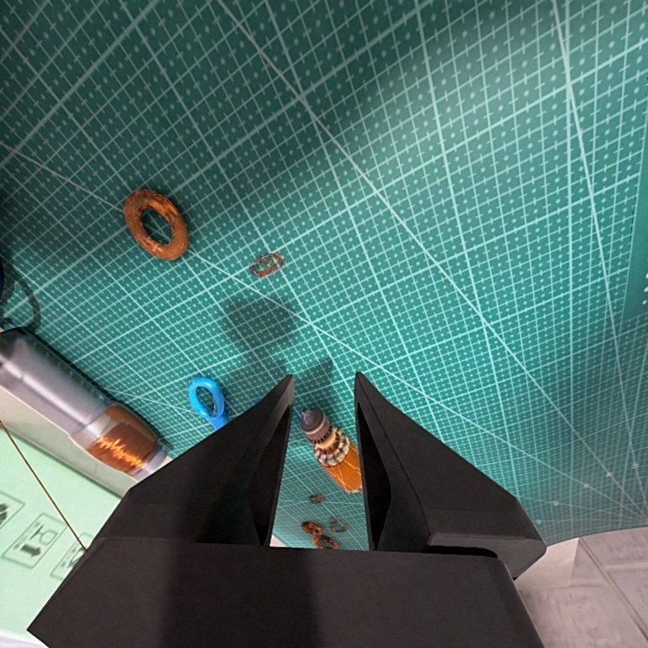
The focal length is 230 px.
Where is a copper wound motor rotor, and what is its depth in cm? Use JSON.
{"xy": [342, 455], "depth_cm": 17.6}
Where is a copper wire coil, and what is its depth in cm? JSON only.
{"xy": [180, 239], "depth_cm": 13.1}
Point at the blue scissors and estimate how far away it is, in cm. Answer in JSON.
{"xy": [216, 418], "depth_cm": 19.5}
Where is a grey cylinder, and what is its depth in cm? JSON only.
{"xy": [34, 374], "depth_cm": 16.1}
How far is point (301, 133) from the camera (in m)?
0.110
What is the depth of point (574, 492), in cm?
24.3
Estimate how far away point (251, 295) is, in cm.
15.0
